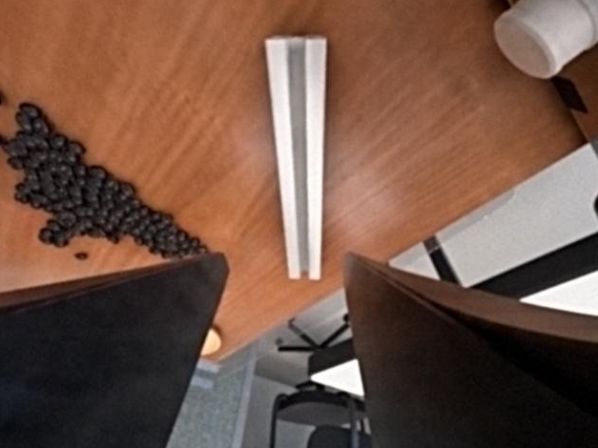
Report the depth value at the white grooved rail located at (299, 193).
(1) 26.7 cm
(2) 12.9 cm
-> 2
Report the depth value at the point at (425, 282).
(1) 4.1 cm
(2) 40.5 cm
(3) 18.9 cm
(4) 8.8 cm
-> 1
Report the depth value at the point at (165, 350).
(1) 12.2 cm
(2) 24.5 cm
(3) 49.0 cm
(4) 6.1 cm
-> 4
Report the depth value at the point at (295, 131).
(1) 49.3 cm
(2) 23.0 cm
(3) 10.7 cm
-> 3
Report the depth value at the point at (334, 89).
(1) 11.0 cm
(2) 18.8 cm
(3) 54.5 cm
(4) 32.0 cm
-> 1
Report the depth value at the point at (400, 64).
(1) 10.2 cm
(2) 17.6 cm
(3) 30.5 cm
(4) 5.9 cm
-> 1
